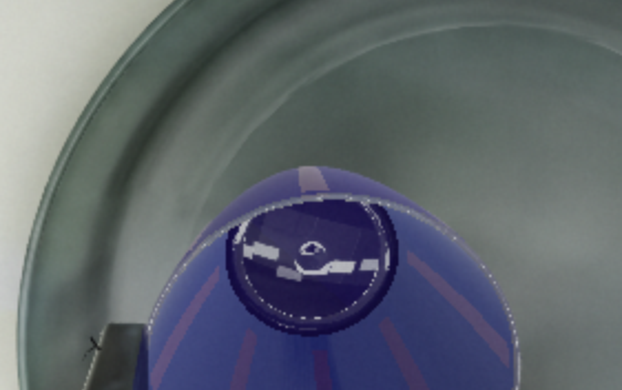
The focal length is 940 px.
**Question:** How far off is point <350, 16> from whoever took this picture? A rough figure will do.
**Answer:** 25 centimetres

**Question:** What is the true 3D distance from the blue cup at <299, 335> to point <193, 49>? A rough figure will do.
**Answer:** 9 centimetres

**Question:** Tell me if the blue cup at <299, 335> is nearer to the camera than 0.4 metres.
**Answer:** yes

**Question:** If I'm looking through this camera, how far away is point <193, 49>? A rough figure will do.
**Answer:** 24 centimetres

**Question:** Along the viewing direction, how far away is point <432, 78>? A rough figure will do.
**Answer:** 26 centimetres

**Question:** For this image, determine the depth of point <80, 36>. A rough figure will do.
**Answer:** 26 centimetres

